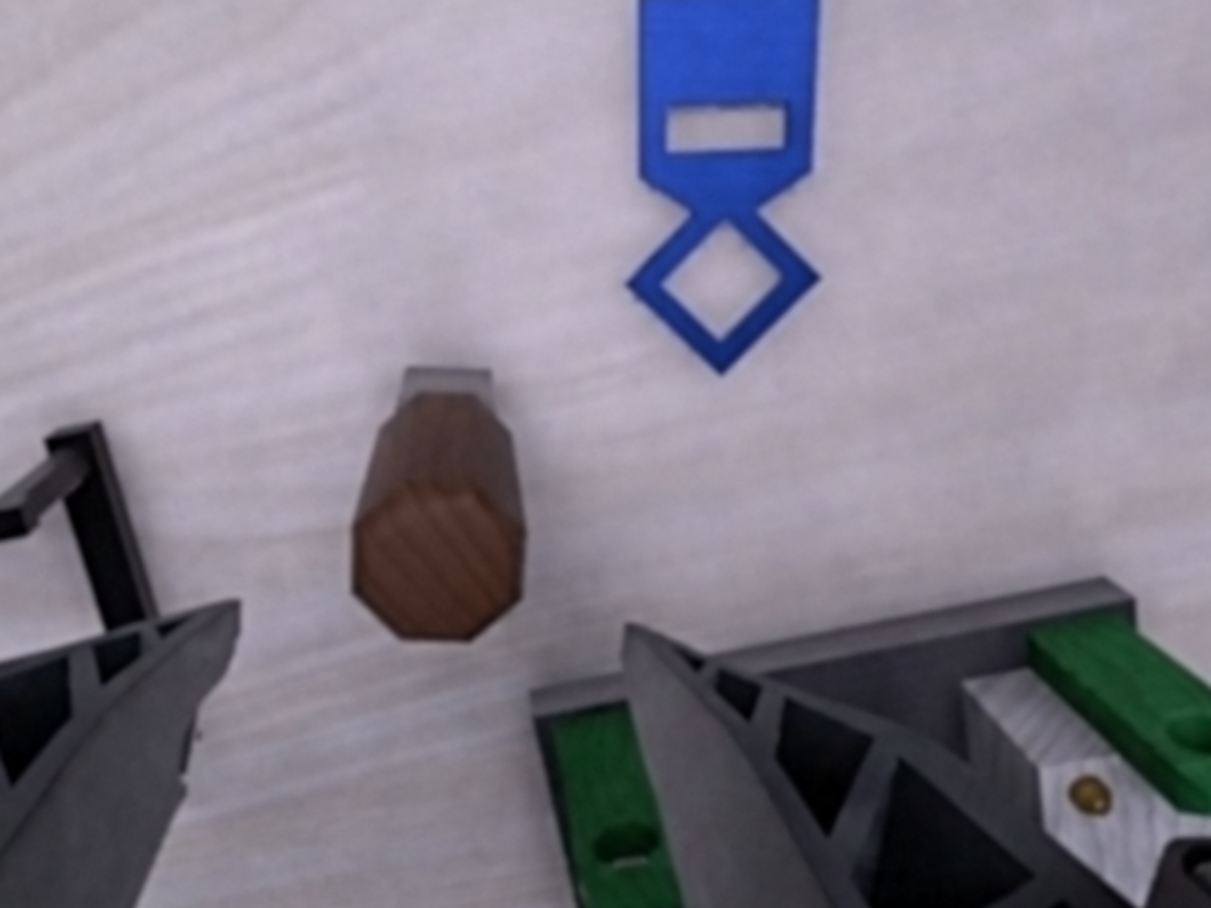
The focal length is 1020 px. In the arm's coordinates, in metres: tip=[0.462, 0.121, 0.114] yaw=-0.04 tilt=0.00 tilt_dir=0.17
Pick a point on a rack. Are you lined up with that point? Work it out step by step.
Rack: pixel (103, 541)
Spot straight below the gripper: (436, 563)
Gap right in the image ≈ -0.070 m
Gap up in the image ≈ -0.032 m, ignoring height (the point only appears above the landing spot because of the viewpoint)
Image right, in the arm's axes = (cos(yaw), sin(yaw)) = (cos(-0.04), sin(-0.04)) = (0.999, -0.040)
Image up, in the arm's axes = (-sin(yaw), cos(yaw)) = (0.040, 0.999)
Move = gap right * image right + gap up * image up = -0.070 * (0.999, -0.040) + (-0.032) * (0.040, 0.999) = (-0.071, -0.029) m
Goal = tip + move = (0.462, 0.121) + (-0.071, -0.029) = (0.391, 0.092) m
Length of the move = sqrt((-0.071)^2 + (-0.029)^2) = 0.077 m
Lined up (within 0.02 m)? 0.077 >= 0.02, so no
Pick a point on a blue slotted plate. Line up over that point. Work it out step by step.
Blue slotted plate: pixel (708, 59)
Spot straight below the gripper: (436, 563)
Gap right in the image ≈ 0.047 m
Gap up in the image ≈ 0.072 m
Image right, in the arm's axes = (cos(yaw), sin(yaw)) = (cos(-0.04), sin(-0.04)) = (0.999, -0.040)
Image up, in the arm's axes = (-sin(yaw), cos(yaw)) = (0.040, 0.999)
Move = gap right * image right + gap up * image up = 0.047 * (0.999, -0.040) + 0.072 * (0.040, 0.999) = (0.050, 0.070) m
Goal = tip + move = (0.462, 0.121) + (0.050, 0.070) = (0.512, 0.191) m
Length of the move = sqrt(0.050^2 + 0.070^2) = 0.086 m
Lined up before moving (within 0.02 m)? 0.086 >= 0.02, so no
